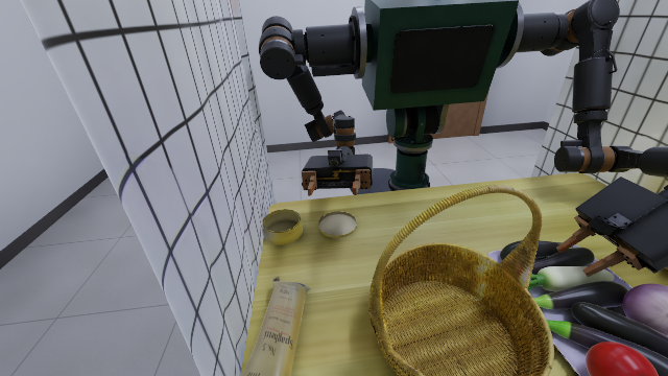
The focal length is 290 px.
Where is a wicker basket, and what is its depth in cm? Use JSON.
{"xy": [434, 329], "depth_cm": 47.9}
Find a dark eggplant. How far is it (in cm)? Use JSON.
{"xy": [563, 299], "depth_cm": 49.3}
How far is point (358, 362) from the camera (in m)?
0.45
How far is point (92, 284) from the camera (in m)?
1.58
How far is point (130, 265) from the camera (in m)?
1.69
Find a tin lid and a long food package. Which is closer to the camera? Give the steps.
Tin lid: pixel (339, 229), depth: about 72.4 cm
Long food package: pixel (280, 345), depth: about 43.0 cm
Comparison: 43.0 < 72.4
Answer: long food package
